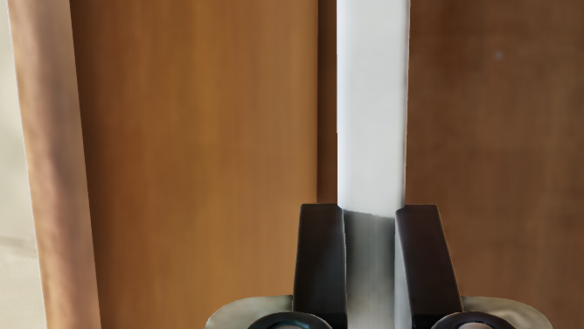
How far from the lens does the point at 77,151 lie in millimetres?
147

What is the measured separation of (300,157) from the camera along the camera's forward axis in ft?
0.959

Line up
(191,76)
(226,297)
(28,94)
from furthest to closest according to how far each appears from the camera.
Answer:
(226,297), (191,76), (28,94)

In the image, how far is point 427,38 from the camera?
11.45 inches

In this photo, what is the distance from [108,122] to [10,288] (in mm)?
811

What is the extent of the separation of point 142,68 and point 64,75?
0.081 ft

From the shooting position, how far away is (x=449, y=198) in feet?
1.015

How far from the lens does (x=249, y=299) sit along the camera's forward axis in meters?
0.128

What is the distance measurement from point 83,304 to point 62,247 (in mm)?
11

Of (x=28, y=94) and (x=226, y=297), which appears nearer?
(x=28, y=94)

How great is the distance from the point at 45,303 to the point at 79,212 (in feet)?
0.066

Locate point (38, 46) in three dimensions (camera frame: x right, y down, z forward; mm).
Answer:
(-38, -18, 142)

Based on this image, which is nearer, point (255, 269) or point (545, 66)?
point (255, 269)

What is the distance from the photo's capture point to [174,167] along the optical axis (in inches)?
7.32

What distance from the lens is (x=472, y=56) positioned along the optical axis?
0.289m

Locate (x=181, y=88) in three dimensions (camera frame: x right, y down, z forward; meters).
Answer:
(-0.022, -0.015, 0.186)

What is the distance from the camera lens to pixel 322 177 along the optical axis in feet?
1.045

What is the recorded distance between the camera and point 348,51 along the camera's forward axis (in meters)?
0.139

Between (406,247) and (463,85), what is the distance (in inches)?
6.55

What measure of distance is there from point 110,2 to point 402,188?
56 mm

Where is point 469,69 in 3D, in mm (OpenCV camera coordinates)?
(57, -30, 291)

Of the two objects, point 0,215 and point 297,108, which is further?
point 0,215

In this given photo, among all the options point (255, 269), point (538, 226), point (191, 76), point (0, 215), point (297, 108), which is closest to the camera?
point (191, 76)
